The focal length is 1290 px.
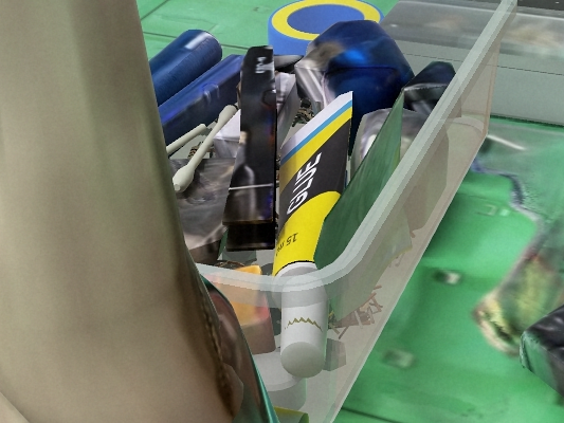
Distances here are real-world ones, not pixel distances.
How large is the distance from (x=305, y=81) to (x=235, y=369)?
175 millimetres

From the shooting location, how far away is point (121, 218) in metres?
0.204

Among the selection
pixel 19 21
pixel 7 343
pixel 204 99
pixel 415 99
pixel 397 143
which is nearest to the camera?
pixel 19 21

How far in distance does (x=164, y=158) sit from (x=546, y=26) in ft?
0.792

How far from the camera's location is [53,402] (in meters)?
0.210

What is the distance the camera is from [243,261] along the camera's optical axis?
348 millimetres

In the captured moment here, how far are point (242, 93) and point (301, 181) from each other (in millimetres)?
49

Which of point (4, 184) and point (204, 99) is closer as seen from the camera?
point (4, 184)

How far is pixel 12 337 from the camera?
0.683 ft

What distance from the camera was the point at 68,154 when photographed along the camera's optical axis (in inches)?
7.66

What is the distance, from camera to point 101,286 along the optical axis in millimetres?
206

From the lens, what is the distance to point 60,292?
20.4cm

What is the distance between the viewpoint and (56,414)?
211 mm

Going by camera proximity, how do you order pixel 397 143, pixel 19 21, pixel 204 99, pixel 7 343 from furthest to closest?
1. pixel 204 99
2. pixel 397 143
3. pixel 7 343
4. pixel 19 21

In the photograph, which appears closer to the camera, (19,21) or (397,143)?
(19,21)

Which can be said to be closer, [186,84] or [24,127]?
[24,127]

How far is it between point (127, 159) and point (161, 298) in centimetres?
2.7

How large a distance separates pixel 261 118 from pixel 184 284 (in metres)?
0.155

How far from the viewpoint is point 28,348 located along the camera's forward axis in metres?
0.208

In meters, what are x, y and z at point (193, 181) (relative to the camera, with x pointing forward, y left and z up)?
(0.360, 0.025, 0.008)

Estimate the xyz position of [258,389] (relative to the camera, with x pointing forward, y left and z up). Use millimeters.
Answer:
(236, 4, -33)

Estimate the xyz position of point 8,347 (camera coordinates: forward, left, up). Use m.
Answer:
(0.209, 0.044, -0.022)

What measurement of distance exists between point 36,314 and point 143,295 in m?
0.018
